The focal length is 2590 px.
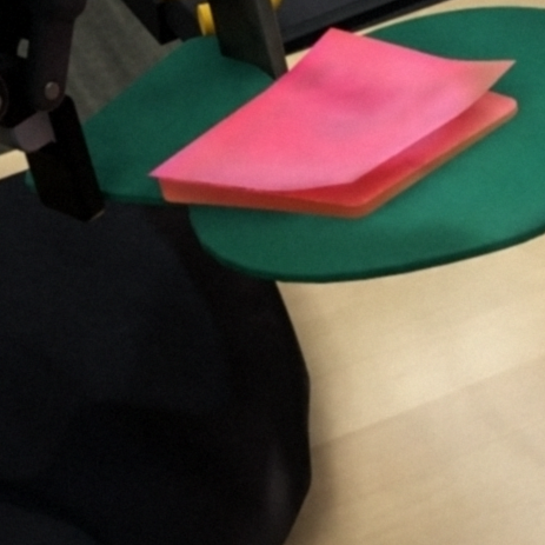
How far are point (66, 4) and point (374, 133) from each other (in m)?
0.086

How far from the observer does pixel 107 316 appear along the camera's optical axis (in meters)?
0.835

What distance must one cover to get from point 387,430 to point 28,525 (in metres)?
0.213

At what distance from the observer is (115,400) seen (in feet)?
2.617

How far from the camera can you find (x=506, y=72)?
68.5 cm

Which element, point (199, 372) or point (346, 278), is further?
point (199, 372)

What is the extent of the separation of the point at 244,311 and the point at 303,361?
1.06 inches

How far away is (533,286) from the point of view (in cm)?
90.4

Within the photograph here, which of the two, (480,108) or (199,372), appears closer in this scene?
(480,108)

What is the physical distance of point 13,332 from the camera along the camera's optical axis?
81.9 cm

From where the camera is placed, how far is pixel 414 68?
68.2 centimetres

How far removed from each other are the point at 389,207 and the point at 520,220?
0.037 metres

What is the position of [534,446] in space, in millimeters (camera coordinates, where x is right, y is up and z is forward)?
(86, -57, 852)

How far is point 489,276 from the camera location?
90.8 centimetres

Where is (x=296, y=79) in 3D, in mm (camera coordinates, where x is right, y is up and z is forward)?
(6, 52, 696)

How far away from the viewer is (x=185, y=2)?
1.173m

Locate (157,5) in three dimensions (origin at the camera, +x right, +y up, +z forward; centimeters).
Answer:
(-5.3, 12.3, 119.2)

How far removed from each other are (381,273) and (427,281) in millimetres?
280

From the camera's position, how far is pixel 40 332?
32.42 inches

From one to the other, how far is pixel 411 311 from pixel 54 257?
0.422 feet
